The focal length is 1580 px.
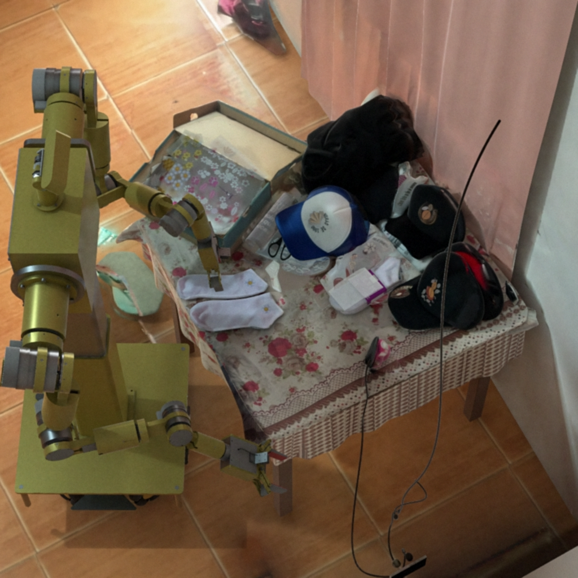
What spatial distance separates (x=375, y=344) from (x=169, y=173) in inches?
32.14

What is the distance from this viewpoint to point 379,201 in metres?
4.55

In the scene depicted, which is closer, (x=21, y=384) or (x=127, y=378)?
(x=21, y=384)

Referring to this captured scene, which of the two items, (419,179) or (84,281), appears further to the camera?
(419,179)

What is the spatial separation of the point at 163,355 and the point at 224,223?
0.56m

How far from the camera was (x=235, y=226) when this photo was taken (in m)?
4.48

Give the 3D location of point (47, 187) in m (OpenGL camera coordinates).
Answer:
(-0.542, 0.229, -3.551)

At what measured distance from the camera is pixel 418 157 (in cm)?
469.1

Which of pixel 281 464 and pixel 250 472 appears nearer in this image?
pixel 250 472

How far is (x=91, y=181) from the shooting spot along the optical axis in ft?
12.77

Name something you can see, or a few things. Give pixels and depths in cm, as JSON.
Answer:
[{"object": "white daisy sock", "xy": [255, 314], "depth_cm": 445.1}, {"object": "black cap", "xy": [435, 229], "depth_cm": 449.7}]

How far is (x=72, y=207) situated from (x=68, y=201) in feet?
0.06

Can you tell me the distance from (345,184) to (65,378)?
4.159 ft

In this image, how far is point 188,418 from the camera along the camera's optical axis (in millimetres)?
3925

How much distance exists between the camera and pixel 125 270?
207.59 inches

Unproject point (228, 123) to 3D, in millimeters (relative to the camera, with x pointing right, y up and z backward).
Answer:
(-183, 499, -4767)

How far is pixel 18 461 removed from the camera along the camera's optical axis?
473.1cm

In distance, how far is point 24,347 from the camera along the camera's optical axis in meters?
3.62
